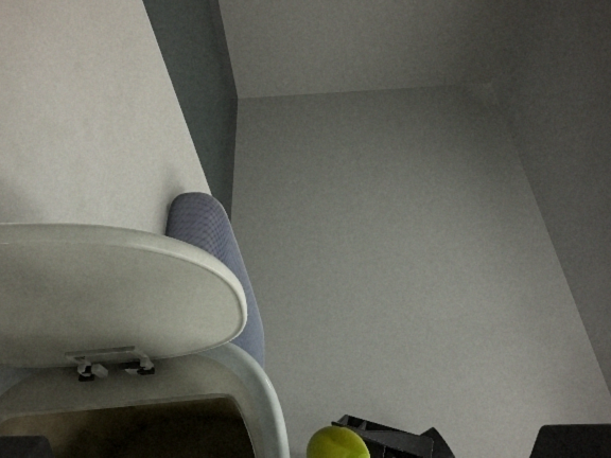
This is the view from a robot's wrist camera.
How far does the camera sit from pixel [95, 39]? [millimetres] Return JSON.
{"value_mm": 298}
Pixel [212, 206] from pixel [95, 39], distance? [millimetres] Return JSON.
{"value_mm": 188}
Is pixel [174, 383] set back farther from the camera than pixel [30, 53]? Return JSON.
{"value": false}
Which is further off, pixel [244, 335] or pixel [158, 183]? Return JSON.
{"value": "pixel [244, 335]"}
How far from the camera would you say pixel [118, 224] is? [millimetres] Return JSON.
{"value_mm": 321}
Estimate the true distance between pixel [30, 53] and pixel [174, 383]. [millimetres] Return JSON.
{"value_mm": 188}
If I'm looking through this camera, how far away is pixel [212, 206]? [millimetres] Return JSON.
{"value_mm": 441}
